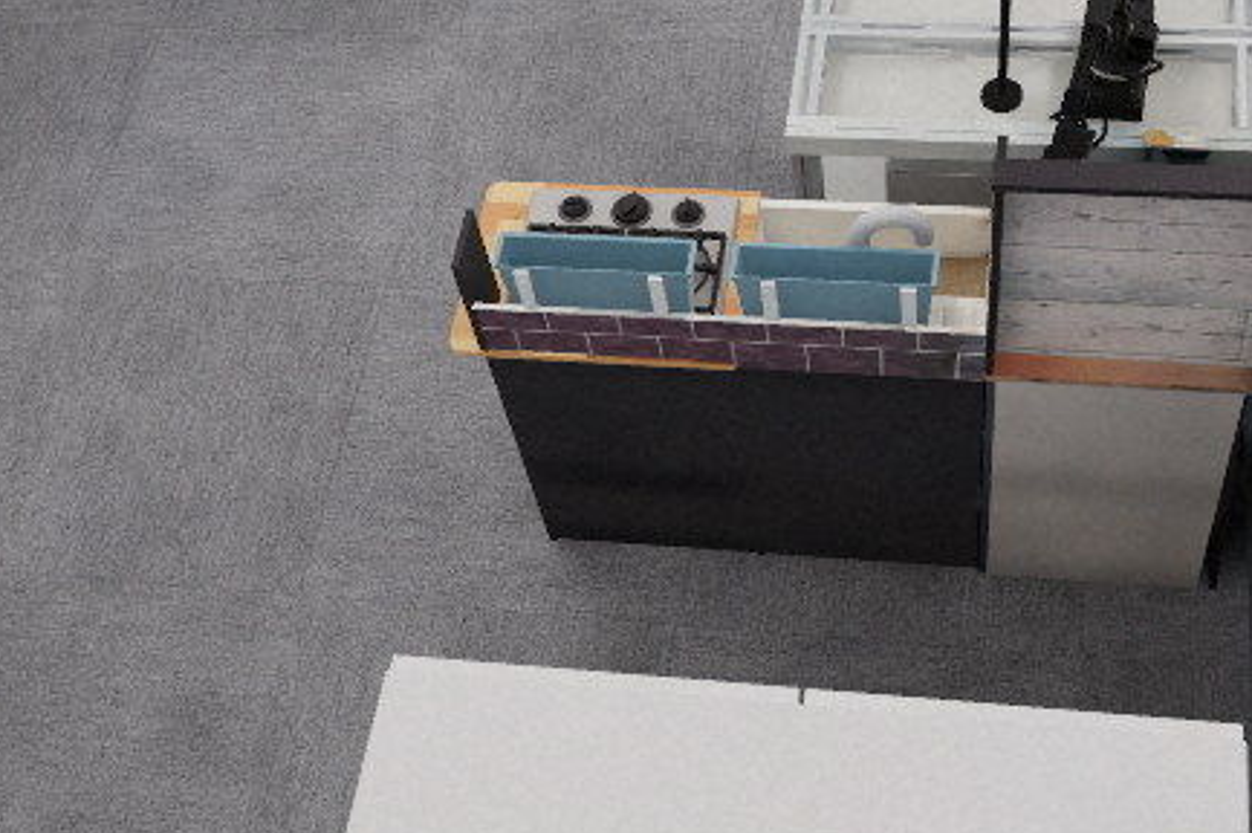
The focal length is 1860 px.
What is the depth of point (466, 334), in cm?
247.6
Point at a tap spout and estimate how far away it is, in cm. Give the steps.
Pixel: (897, 215)
Edge pixels: (853, 224), (933, 227)
Apparent span = √((933 − 853)² + (227 − 224)²) = 80 px
Real span ≈ 9.7 cm
Depth = focal length × real span / apparent span = 1860 × 9.7 / 80 = 225.5 cm
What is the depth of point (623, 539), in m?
2.866
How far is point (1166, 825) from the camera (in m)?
1.816
